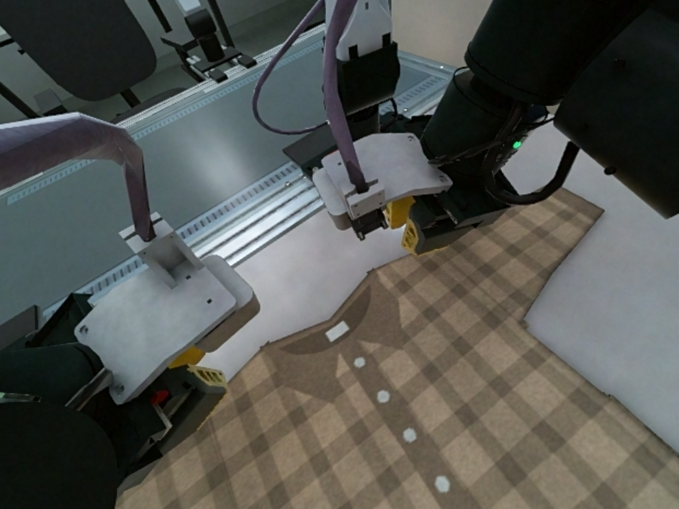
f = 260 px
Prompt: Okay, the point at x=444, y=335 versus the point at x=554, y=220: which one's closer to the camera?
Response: The point at x=444, y=335

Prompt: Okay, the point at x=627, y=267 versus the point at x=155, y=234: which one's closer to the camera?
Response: The point at x=155, y=234

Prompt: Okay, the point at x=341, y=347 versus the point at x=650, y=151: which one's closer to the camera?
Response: The point at x=650, y=151

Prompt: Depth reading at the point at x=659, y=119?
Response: ~86 millimetres

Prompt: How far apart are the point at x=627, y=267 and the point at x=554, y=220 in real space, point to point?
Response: ~78 millimetres

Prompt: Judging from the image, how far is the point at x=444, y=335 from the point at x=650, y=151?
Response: ~202 millimetres

